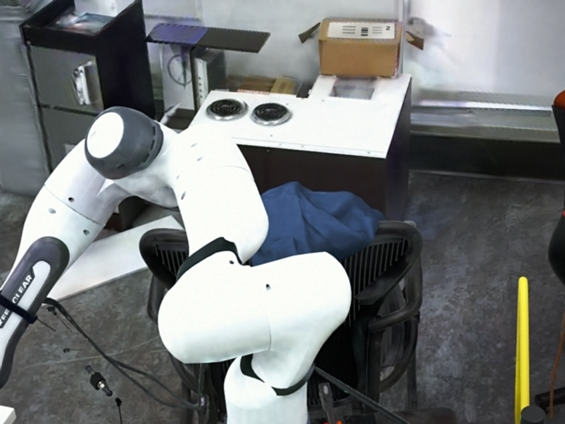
3D distance between the surface at (529,410) and the surface at (390,187) (feet) = 7
3D distance between the surface at (247,218) and the surface at (383,375) (feet) = 4
3D distance between the surface at (373,418) and the surface at (72,365) (feet) = 5
distance camera to the surface at (390,187) (feet) = 11
camera depth of the surface at (373,418) (feet) = 6
further back: the surface at (72,365) or the surface at (247,218) = surface at (72,365)
shallower of the surface at (332,365) and the surface at (529,410) = surface at (529,410)
